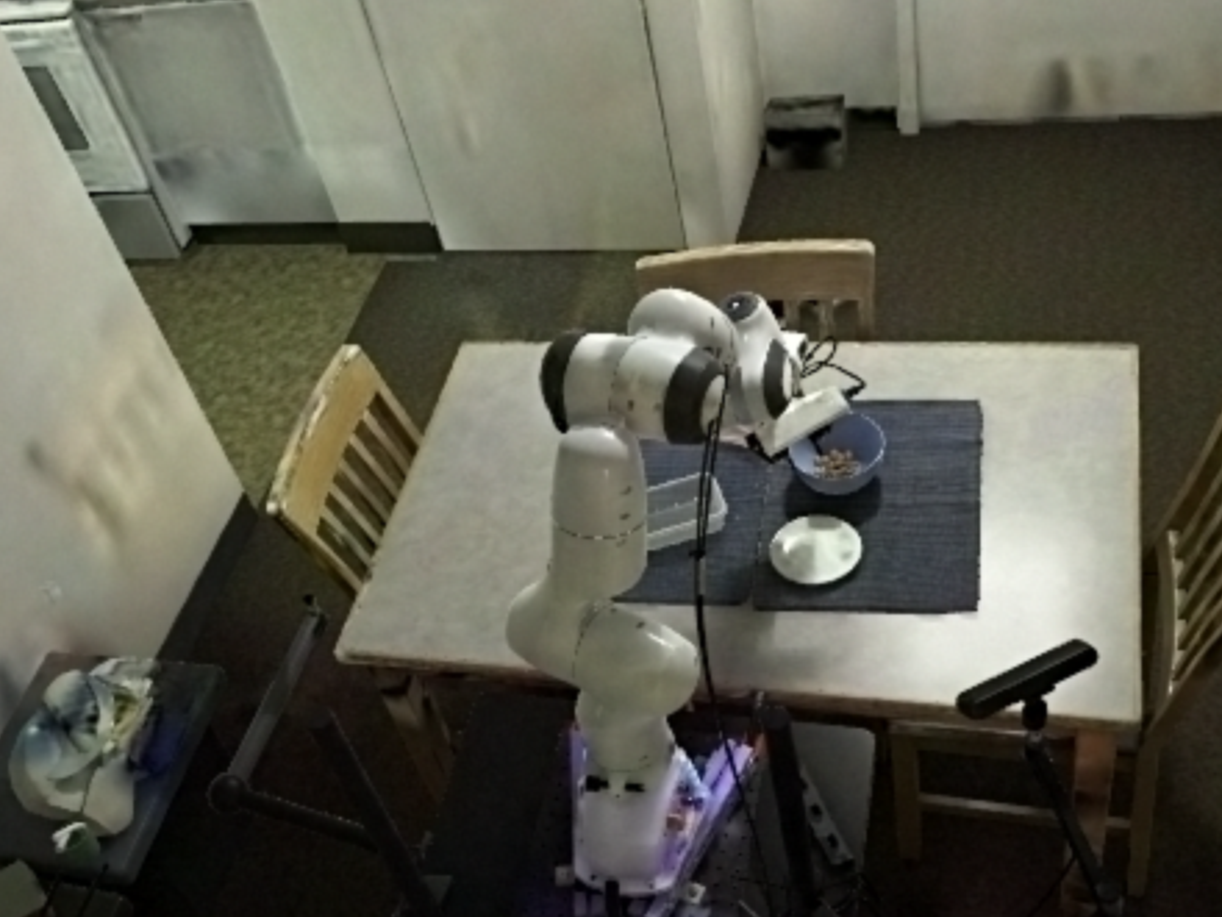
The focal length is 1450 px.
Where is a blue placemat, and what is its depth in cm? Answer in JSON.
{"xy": [901, 532], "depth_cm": 224.5}
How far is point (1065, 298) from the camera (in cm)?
357.4
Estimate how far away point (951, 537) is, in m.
2.21
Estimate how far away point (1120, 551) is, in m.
2.13
